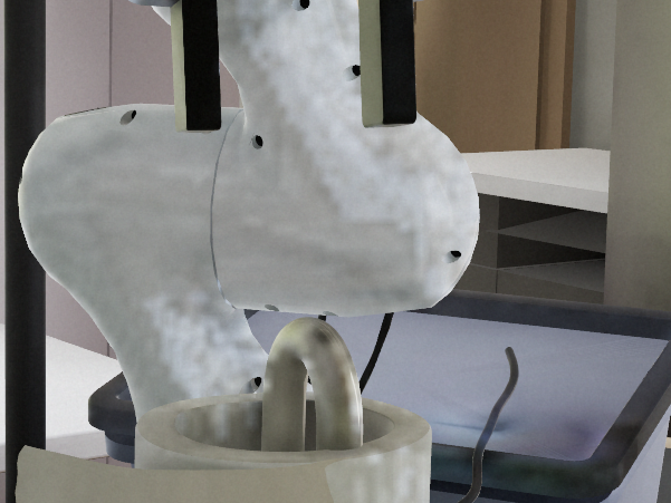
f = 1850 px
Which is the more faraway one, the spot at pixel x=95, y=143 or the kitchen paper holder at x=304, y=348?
The spot at pixel x=95, y=143.

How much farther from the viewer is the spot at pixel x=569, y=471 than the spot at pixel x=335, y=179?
16.8 centimeters.

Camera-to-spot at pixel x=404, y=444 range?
35.1 centimeters.

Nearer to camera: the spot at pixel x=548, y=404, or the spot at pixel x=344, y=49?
The spot at pixel x=344, y=49.

